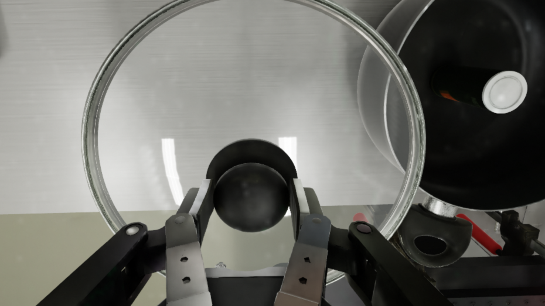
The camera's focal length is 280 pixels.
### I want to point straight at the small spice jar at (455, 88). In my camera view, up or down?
Up.

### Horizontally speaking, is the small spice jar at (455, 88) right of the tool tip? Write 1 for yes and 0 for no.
1

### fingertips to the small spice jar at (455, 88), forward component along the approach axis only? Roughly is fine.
14 centimeters.

